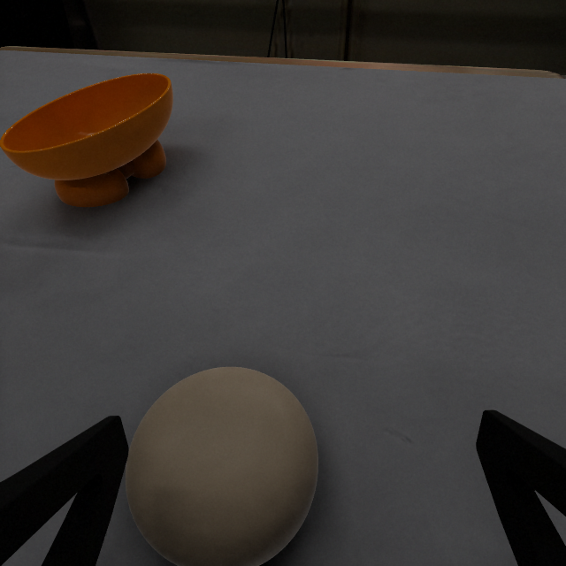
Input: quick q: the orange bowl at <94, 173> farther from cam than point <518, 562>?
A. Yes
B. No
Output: A.
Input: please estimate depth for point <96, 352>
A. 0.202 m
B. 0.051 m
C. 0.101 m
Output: A.
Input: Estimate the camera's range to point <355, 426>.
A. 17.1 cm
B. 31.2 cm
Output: A.
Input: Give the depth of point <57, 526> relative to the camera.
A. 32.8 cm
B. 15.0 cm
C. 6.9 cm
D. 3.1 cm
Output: B.
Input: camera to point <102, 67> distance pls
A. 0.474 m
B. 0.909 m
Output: A.
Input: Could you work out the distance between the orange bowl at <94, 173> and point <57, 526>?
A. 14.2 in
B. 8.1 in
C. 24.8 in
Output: B.
